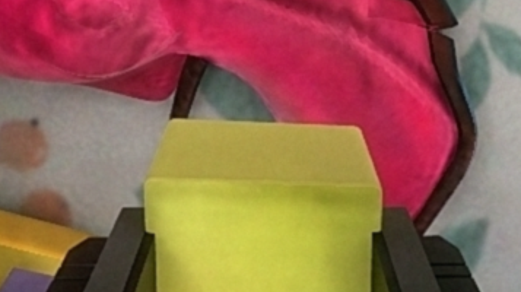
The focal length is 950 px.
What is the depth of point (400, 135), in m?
0.33
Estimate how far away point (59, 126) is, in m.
0.34
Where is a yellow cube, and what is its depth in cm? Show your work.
Location: (304, 235)
Opposite edges: (156, 256), (370, 264)
Span in pixels = sqrt((370 - 156)^2 + (264 - 256)^2) = 214 px
Real span ≈ 3.2 cm
Distance from the camera = focal length * real span / span in pixels = 950 * 3.2 / 214 = 14.2 cm
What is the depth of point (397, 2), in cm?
32.6
